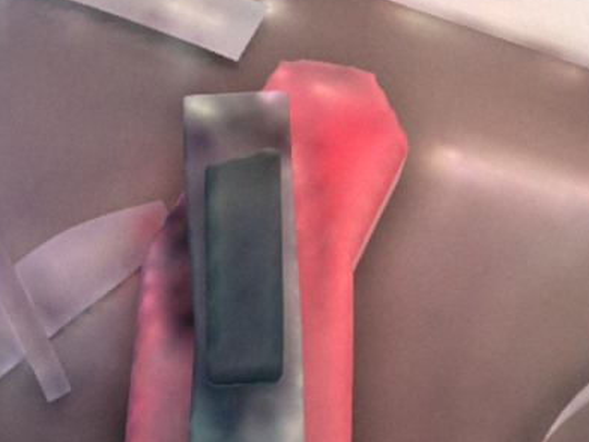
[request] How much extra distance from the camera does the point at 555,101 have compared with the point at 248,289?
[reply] 37 mm
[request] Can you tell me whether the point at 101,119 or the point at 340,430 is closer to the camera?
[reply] the point at 340,430
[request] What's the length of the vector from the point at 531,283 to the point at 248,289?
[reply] 52 mm
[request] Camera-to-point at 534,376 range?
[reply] 130 mm
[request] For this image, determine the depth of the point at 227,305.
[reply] 110 mm
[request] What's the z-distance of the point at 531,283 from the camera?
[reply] 135 mm
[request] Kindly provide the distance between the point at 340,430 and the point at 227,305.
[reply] 24 mm
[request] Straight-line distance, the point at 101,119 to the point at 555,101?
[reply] 81 mm
